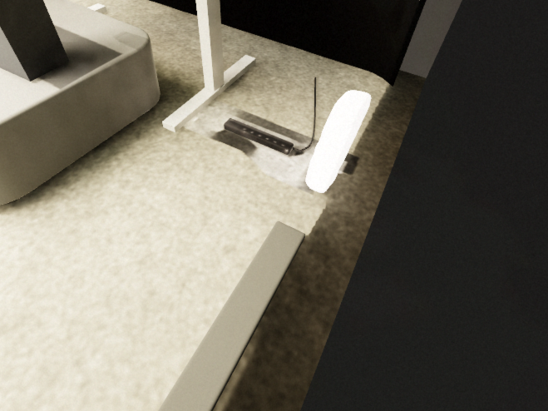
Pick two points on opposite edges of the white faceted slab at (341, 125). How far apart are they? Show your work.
True size ≈ 33.6 cm
Edge pixels: (312, 189), (358, 90)
Size in pixels = √((358 − 312)² + (189 − 90)²) = 109 px
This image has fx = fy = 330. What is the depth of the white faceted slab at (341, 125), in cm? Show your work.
Depth = focal length × true size / size in pixels = 330 × 33.6 / 109 = 101.7 cm
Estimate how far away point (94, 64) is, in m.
1.095
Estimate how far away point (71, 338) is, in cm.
82.1
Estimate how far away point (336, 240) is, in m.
1.060
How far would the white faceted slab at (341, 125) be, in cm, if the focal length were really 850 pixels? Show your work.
Depth = focal length × true size / size in pixels = 850 × 33.6 / 109 = 262.0 cm
